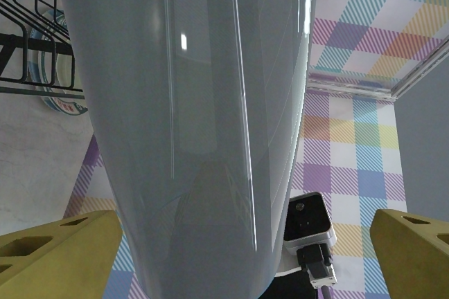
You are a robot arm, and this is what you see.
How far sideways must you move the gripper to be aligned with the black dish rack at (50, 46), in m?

Left: 0.235m.

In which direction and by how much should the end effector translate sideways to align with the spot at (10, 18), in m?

Left: 0.121m.

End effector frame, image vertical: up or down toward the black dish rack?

Up.

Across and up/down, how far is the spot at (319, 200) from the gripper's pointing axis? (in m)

Right: 0.061m; down: 0.077m.

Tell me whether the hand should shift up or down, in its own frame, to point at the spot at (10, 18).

Up.

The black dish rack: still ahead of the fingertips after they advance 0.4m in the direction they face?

No.

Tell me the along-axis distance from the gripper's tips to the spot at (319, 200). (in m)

0.100m.

